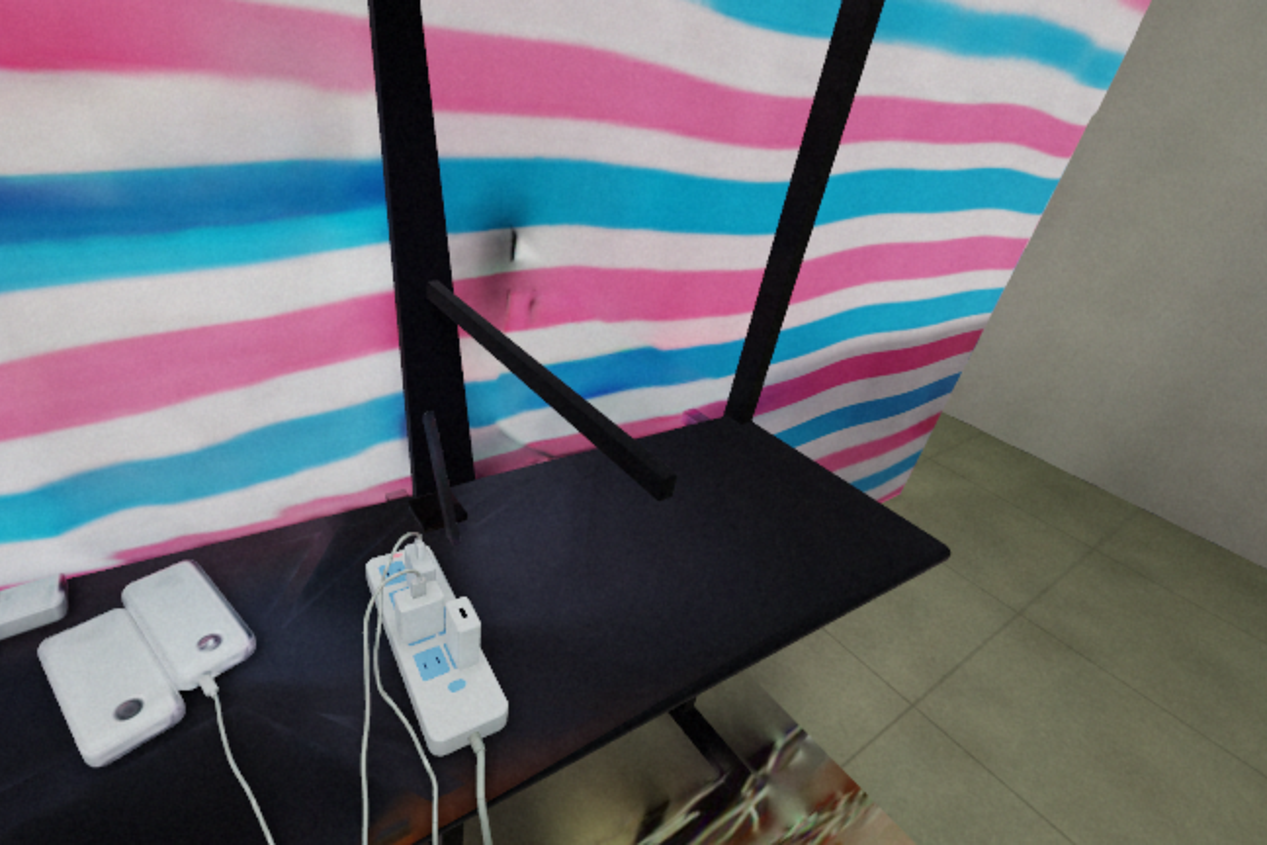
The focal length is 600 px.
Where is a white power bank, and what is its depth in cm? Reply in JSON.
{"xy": [184, 630], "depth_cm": 56.7}
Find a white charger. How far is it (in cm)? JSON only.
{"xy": [468, 634], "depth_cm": 53.6}
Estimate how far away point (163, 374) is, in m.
0.561
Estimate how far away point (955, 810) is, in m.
1.263
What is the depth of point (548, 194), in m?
0.782
